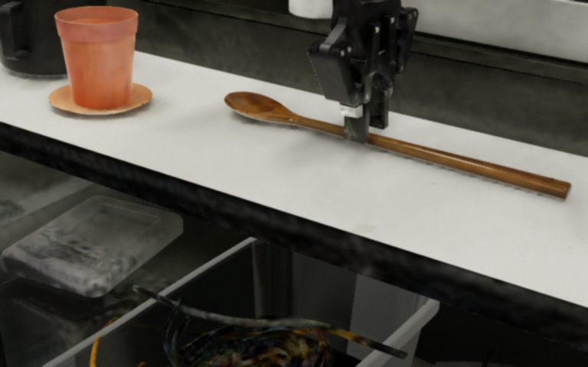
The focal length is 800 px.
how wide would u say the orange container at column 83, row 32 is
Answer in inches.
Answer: Around 2.5 in
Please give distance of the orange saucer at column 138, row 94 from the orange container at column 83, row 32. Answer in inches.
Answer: Around 3.9 in
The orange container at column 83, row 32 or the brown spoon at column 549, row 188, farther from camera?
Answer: The orange container
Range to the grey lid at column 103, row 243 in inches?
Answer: Around 38.3 in
